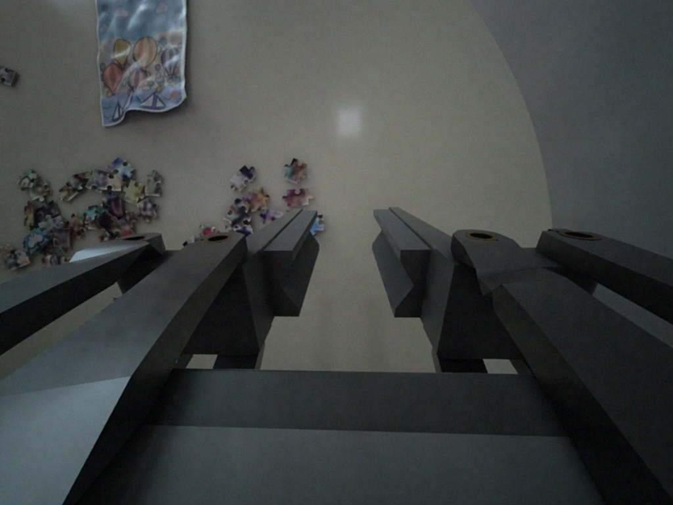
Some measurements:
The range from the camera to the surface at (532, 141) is 18 centimetres.
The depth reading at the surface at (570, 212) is 35 centimetres.
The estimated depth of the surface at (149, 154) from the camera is 20 centimetres.
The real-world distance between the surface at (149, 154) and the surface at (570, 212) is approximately 58 centimetres.
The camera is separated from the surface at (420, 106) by 19 centimetres.
